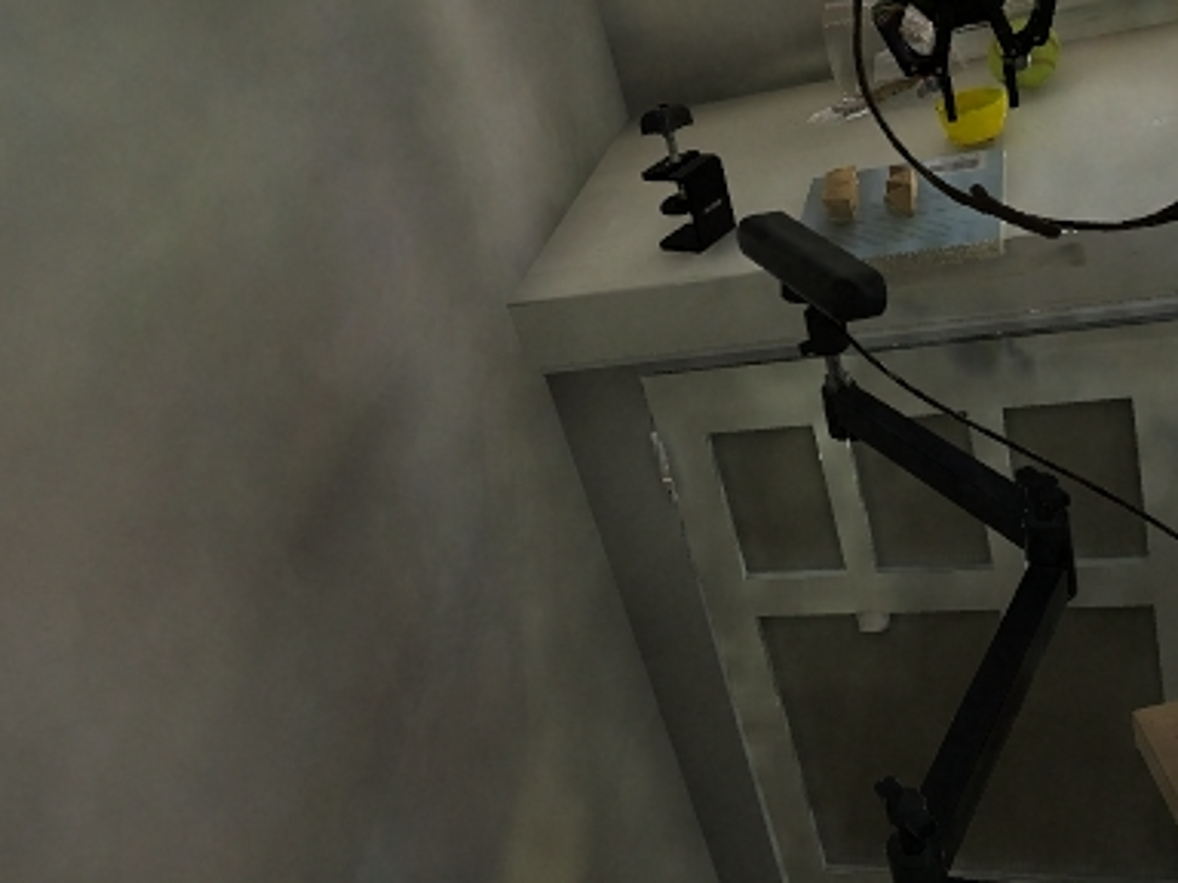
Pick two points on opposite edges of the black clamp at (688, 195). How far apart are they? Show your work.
True span: about 12.7 cm
Edge pixels: (664, 101), (703, 250)
Apparent span = sqrt((703 - 664)^2 + (250 - 101)^2) = 154 px
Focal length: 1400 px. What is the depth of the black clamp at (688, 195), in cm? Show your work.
Distance from the camera = focal length * true span / apparent span = 1400 * 12.7 / 154 = 115.5 cm
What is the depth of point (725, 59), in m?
1.507
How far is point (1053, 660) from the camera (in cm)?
128.3
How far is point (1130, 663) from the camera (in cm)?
125.9
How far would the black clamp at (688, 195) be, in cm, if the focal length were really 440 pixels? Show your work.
Distance from the camera = focal length * true span / apparent span = 440 * 12.7 / 154 = 36.3 cm
